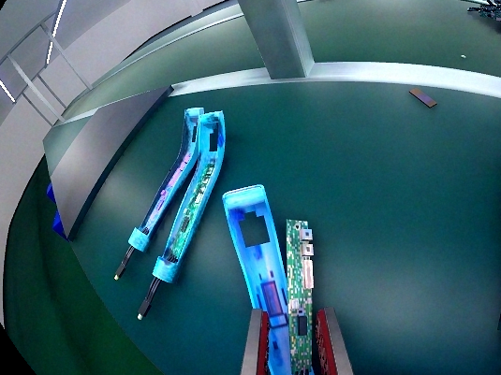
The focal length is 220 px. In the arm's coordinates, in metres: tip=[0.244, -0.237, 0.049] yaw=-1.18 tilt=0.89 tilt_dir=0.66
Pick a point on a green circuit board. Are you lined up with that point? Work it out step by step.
Green circuit board: pixel (298, 269)
Spot straight below the gripper: (298, 319)
Offset right in the picture ≈ 0.000 m
Offset up in the picture ≈ 0.030 m
Picture right, in the arm's axes = (cos(yaw), sin(yaw)) = (cos(-1.18), sin(-1.18)) = (0.381, -0.925)
Picture up, in the arm's axes = (-sin(yaw), cos(yaw)) = (0.925, 0.381)
Move = offset right × picture right + offset up × picture up = 0.000 × (0.381, -0.925) + 0.030 × (0.925, 0.381) = (0.028, 0.011) m
Goal = tip + move = (0.244, -0.237) + (0.028, 0.011) = (0.272, -0.226) m
Length of the move = √(0.028² + 0.011²) = 0.030 m
Lined up (within 0.02 m)? 0.030 ≥ 0.02, so no
